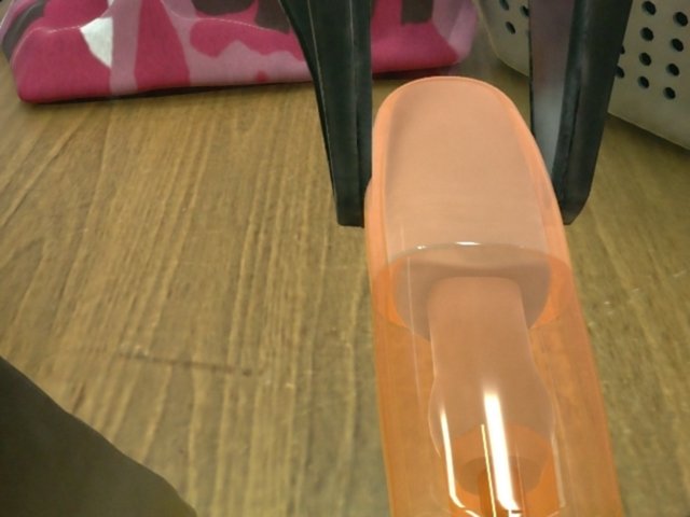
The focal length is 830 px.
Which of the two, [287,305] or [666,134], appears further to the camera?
[666,134]

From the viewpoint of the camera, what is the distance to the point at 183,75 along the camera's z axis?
0.404m

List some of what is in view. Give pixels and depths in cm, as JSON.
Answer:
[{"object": "orange highlighter", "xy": [446, 164], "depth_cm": 11.2}]

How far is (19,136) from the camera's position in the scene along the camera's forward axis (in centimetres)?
38.5

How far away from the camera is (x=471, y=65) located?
0.443 meters

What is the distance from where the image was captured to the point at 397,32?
0.420 metres

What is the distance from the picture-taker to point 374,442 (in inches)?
9.34

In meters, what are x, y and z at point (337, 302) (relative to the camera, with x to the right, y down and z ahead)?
(-0.002, 0.015, 0.287)

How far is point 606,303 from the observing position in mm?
285

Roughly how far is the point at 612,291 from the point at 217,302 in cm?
13.8

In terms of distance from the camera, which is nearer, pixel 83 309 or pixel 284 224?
pixel 83 309

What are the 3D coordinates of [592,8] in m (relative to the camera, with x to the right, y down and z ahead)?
(0.032, -0.032, 0.106)

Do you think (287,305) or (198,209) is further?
(198,209)

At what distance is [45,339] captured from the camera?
27.3 centimetres

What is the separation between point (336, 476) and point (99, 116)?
245 millimetres

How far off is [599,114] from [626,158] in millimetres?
267

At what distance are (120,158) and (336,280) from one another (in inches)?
5.16

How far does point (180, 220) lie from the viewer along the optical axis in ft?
1.077
